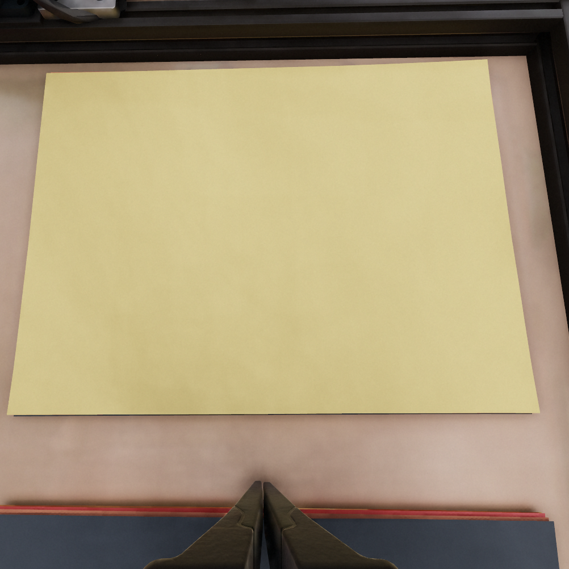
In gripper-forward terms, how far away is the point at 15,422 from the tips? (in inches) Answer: Looks like 0.4 inches.
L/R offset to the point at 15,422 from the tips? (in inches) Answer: Approximately 5.9 inches to the left.
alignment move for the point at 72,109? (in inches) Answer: Correction is 5.1 inches to the left and 9.4 inches up.
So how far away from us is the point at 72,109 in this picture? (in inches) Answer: The point at 72,109 sits about 6.0 inches away.
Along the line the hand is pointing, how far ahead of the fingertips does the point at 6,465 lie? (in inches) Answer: 0.3 inches more.
